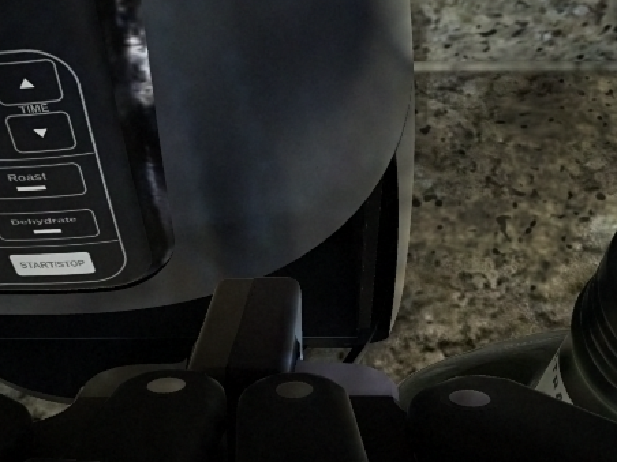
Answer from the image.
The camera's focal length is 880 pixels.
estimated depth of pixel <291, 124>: 25.0 cm.
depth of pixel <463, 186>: 52.0 cm.
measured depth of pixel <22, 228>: 24.5 cm.
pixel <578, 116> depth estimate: 54.9 cm.
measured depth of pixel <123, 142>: 22.7 cm.
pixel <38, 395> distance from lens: 44.4 cm.
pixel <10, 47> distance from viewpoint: 20.1 cm.
